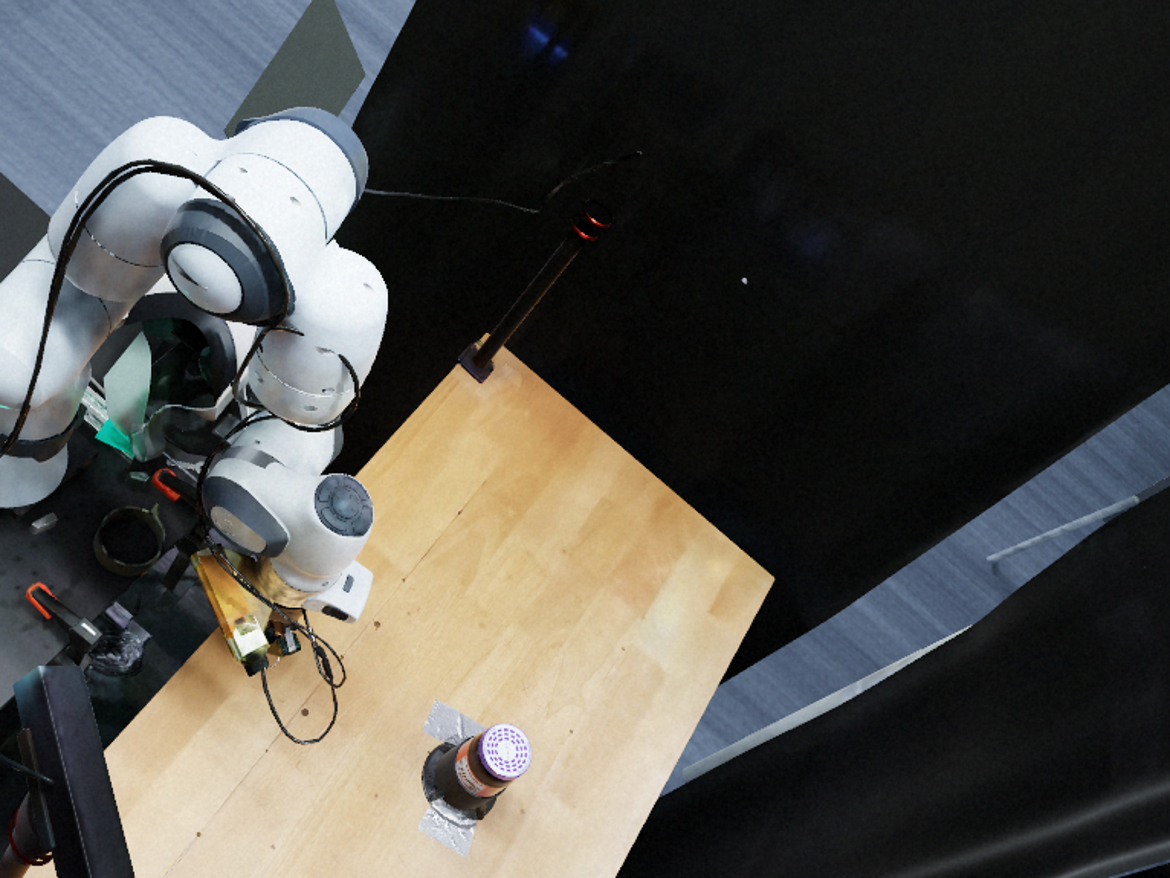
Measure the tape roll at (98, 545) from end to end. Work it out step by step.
Physical size ≈ 8.7 cm
Opposite edges: (93, 546), (164, 535)
Size in pixels = √((164 − 93)² + (546 − 535)²) = 72 px
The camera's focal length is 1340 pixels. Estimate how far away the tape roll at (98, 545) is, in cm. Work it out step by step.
Depth = focal length × physical size ÷ size in pixels = 1340 × 8.7 ÷ 72 = 161.9 cm
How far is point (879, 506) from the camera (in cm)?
200.2
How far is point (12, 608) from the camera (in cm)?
156.9
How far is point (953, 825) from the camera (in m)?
1.632
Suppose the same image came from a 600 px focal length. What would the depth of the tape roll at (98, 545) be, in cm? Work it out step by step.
Depth = focal length × physical size ÷ size in pixels = 600 × 8.7 ÷ 72 = 72.5 cm
